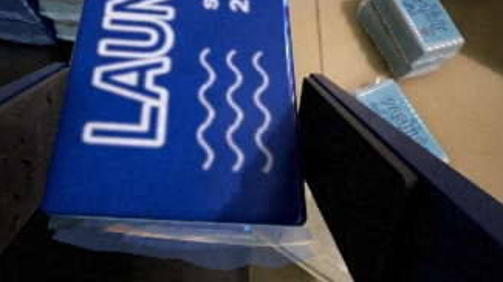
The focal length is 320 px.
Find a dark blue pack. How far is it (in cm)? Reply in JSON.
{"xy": [146, 166], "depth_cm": 7.5}
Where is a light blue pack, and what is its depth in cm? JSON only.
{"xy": [421, 34], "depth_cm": 31.8}
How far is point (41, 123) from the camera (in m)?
0.070
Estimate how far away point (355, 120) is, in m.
0.062
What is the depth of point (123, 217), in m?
0.072
